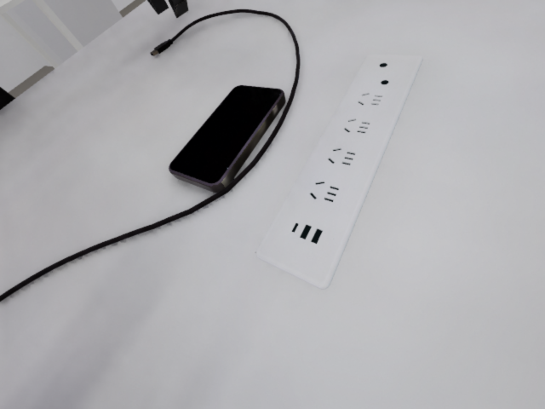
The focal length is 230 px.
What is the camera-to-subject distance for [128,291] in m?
0.207

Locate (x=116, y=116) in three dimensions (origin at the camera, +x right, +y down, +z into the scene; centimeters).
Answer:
(-25.6, -14.4, 38.0)

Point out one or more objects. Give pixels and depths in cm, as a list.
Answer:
- black smartphone (225,131): 26.5 cm
- black usb cable (37,276): 23.7 cm
- white usb socket panel (313,254): 17.9 cm

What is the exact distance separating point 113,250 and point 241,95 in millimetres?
229

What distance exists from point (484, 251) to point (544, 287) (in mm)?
32

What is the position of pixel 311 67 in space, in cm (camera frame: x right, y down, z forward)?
(5.2, -18.5, 31.4)

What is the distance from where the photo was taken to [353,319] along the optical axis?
0.154 metres

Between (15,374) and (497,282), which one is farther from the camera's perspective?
(15,374)

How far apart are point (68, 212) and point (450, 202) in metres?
0.399

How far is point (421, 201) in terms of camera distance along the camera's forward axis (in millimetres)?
183

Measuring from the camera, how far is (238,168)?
0.243 m

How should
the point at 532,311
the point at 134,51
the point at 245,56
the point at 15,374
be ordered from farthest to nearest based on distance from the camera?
the point at 134,51, the point at 245,56, the point at 15,374, the point at 532,311

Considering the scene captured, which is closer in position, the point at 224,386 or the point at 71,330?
the point at 224,386

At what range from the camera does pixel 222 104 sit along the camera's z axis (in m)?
0.295

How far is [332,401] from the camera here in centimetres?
13.5

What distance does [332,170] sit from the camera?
21.4cm

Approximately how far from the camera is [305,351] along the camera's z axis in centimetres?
15.1

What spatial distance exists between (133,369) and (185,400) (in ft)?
0.162
